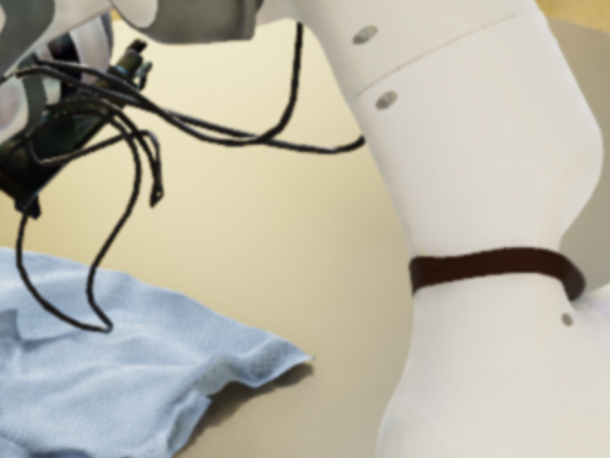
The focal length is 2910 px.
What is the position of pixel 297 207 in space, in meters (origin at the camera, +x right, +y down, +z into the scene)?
(-0.006, -0.018, 2.472)

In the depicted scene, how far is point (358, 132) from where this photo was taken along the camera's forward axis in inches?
101.08

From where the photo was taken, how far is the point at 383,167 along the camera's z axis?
147.5 centimetres

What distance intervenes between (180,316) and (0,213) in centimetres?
28.8

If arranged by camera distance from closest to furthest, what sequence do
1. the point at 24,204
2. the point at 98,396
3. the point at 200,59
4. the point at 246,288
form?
1. the point at 24,204
2. the point at 98,396
3. the point at 246,288
4. the point at 200,59

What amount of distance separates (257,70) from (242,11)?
3.899 ft

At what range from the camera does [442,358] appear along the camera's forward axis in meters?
1.43

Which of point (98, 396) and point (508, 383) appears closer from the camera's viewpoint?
point (508, 383)

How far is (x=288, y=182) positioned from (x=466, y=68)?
107.7 cm

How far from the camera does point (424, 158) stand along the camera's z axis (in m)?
1.45

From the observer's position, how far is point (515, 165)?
143.4 cm

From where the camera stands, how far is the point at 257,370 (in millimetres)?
2250

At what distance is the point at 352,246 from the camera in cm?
240.7

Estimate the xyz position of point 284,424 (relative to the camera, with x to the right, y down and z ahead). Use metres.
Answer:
(-0.015, 0.148, 2.203)

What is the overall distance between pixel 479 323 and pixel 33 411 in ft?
2.85

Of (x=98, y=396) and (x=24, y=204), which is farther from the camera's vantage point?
(x=98, y=396)

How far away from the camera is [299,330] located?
2310mm
